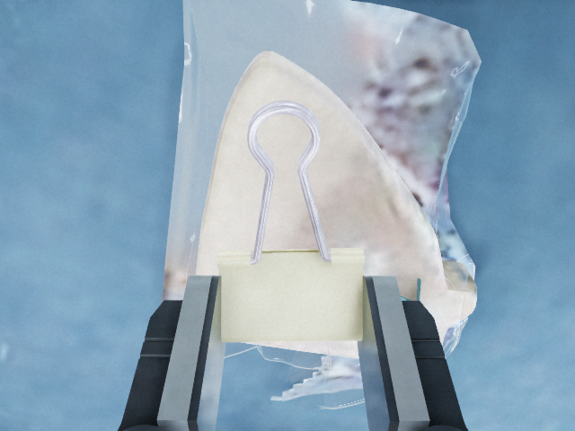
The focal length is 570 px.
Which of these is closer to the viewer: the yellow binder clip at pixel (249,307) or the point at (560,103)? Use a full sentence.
Between the yellow binder clip at pixel (249,307) and the point at (560,103), the one closer to the camera is the yellow binder clip at pixel (249,307).
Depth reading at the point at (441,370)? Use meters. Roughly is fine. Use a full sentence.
The depth of the point at (441,370) is 0.11 meters.
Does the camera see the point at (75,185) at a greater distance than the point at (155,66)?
Yes.
